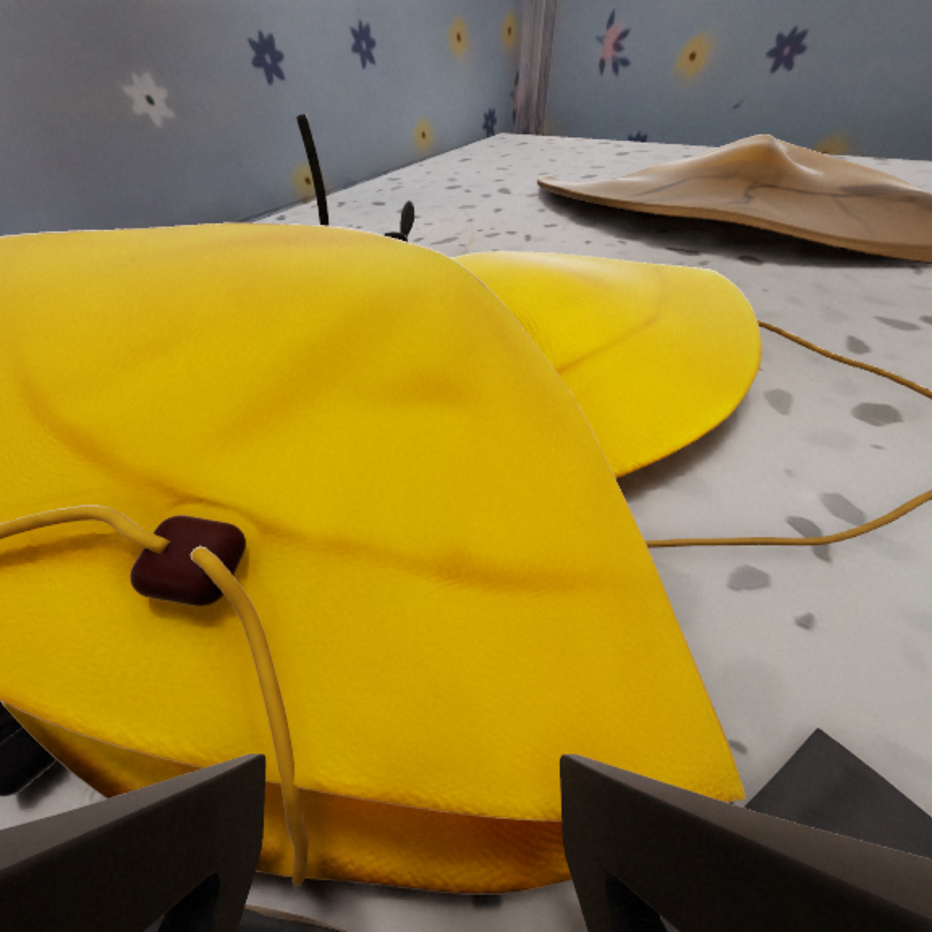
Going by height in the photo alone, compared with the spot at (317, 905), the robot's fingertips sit higher.
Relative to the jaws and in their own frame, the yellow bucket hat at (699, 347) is 13.5cm right, 12.3cm up and 11.2cm forward.
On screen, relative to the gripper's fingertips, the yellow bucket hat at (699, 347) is higher.
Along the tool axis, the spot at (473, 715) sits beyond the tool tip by 1.7cm.
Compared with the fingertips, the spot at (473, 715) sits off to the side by 1.2cm right.
